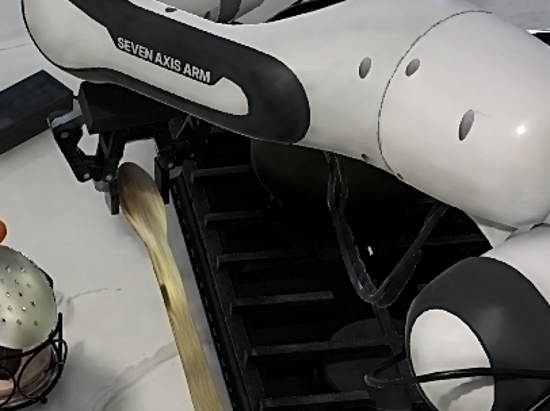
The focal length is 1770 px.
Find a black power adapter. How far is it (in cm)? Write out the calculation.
Position in the image: (15, 118)
Opposite edges: (4, 89), (29, 139)
Size in pixels = √((29 - 4)² + (139 - 89)²) = 56 px
Physical size ≈ 5.6 cm
Depth = focal length × physical size / size in pixels = 1770 × 5.6 / 56 = 177.0 cm
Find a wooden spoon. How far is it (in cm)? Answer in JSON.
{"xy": [134, 194], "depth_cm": 148.0}
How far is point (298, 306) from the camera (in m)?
1.56
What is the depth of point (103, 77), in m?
1.19
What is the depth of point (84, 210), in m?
1.69
